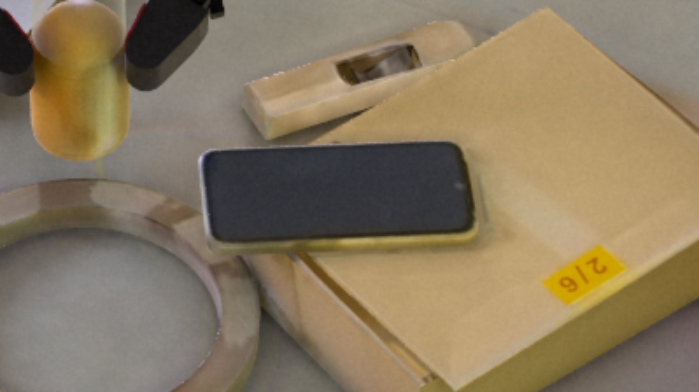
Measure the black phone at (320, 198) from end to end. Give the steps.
Actual size ≈ 16.4 cm
Endpoints: (201, 203), (472, 192)
Size in the image = sqrt((472 - 201)^2 + (203 - 192)^2) = 271 px
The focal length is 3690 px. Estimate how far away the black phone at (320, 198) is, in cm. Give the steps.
Distance = focal length * actual size / size in the image = 3690 * 16.4 / 271 = 223.3 cm
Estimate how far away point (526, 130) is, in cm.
227.6
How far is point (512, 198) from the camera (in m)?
2.239
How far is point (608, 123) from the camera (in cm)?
227.9
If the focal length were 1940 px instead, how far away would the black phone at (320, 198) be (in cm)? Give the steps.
Distance = focal length * actual size / size in the image = 1940 * 16.4 / 271 = 117.4 cm
